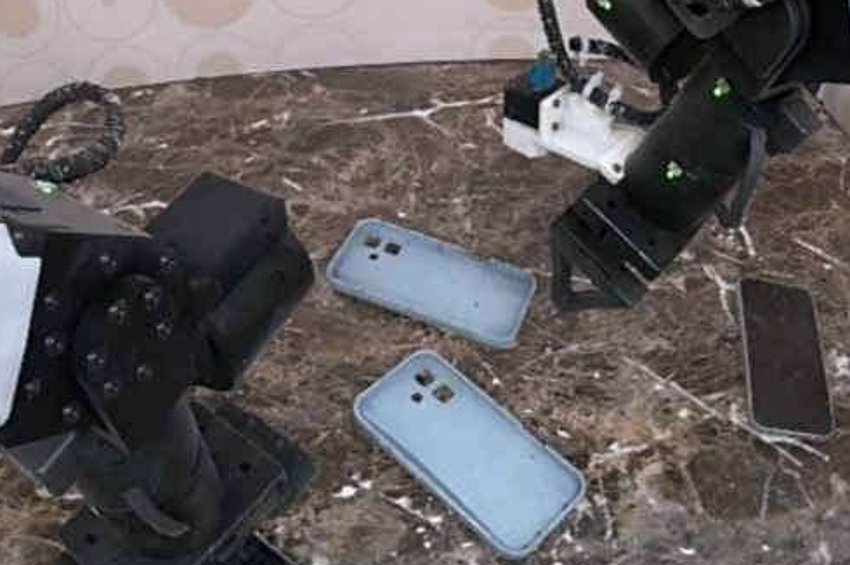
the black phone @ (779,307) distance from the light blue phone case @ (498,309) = 234 mm.
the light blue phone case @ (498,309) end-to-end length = 152 mm.
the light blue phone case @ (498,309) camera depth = 533 mm.
